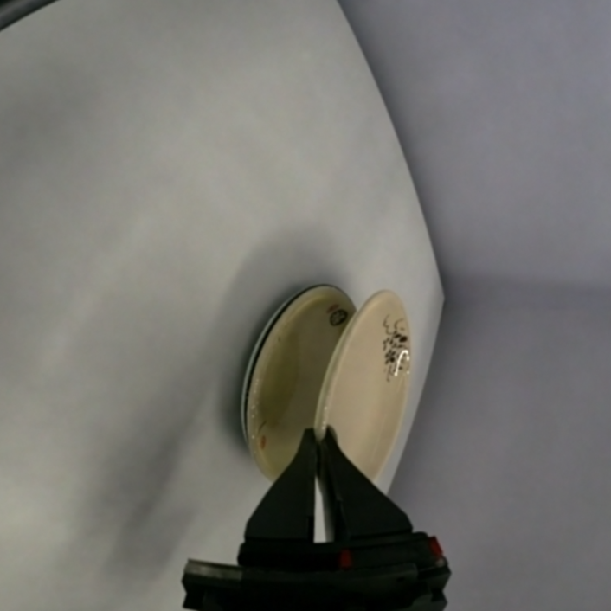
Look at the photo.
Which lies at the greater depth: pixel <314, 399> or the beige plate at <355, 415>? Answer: pixel <314, 399>
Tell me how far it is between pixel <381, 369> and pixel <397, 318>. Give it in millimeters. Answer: 43 mm
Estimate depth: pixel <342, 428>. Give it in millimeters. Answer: 201 mm
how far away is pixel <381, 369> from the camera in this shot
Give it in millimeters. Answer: 251 mm
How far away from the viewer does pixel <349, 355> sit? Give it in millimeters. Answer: 199 mm
